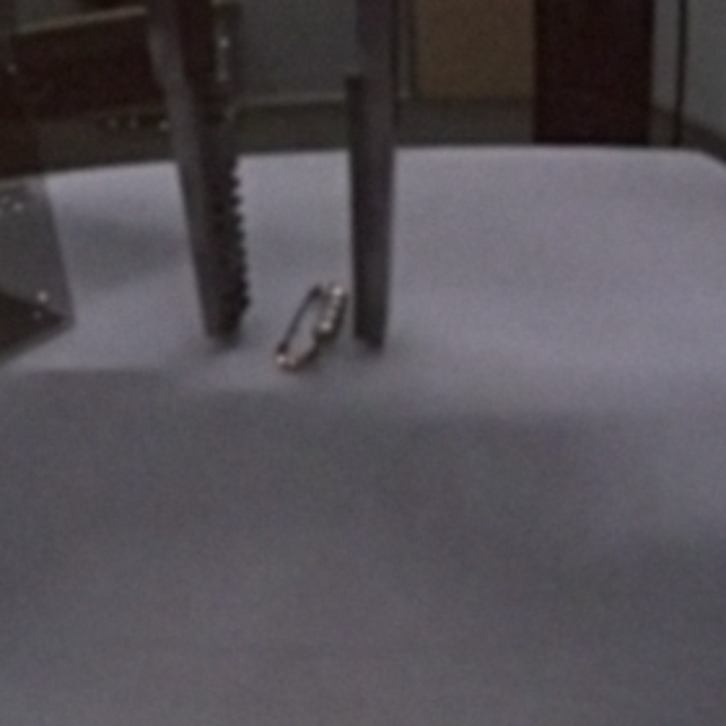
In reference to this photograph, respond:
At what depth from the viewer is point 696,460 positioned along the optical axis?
0.11m

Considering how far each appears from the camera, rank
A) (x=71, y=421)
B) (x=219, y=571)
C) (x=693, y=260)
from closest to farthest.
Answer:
1. (x=219, y=571)
2. (x=71, y=421)
3. (x=693, y=260)

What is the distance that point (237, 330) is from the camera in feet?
0.49

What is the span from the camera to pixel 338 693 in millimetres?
72

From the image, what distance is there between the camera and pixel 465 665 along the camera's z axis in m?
0.07

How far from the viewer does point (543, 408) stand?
4.78 inches

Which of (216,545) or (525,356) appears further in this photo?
(525,356)

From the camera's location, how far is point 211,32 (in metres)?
0.12

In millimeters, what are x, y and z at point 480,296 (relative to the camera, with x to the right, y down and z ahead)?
(29, -16, 162)

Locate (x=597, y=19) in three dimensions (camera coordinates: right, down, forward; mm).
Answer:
(282, -384, 669)

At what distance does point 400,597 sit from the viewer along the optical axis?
85mm

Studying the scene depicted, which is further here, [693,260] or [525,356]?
[693,260]

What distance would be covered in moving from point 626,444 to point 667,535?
0.073 feet

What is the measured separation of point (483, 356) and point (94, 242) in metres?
0.14

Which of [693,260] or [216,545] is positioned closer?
[216,545]

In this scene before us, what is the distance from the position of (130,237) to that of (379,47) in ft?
0.43

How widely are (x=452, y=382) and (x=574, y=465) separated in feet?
0.10

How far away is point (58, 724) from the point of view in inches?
2.56

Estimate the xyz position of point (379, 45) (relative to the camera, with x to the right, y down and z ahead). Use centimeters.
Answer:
(0.4, -5.3, 10.4)

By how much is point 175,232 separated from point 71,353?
8.0 centimetres

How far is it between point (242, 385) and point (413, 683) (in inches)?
2.85

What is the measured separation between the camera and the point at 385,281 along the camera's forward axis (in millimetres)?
131

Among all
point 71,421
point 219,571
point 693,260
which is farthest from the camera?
point 693,260
